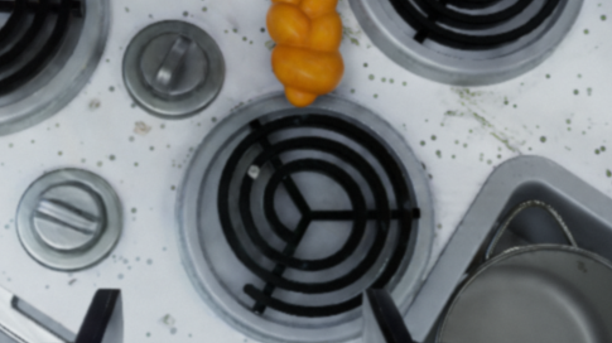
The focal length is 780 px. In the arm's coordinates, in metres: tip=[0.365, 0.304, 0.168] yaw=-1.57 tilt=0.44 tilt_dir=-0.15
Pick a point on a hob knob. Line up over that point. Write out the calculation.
Hob knob: pixel (167, 59)
Where the gripper would land: (210, 321)
Error right in the picture ~ -0.023 m
Error up in the picture ~ 0.130 m
Picture right, in the arm's axes = (cos(yaw), sin(yaw)) = (cos(-1.57), sin(-1.57)) = (0.001, -1.000)
Picture up, in the arm's axes = (-sin(yaw), cos(yaw)) = (1.000, 0.001)
Move = error right * picture right + error up * picture up = -0.023 * (0.001, -1.000) + 0.130 * (1.000, 0.001) = (0.130, 0.023) m
Goal = tip + move = (0.365, 0.304) + (0.130, 0.023) = (0.495, 0.327) m
Length of the move = sqrt(0.130**2 + 0.023**2) = 0.132 m
Lined up before moving (within 0.02 m)? 0.132 >= 0.02, so no
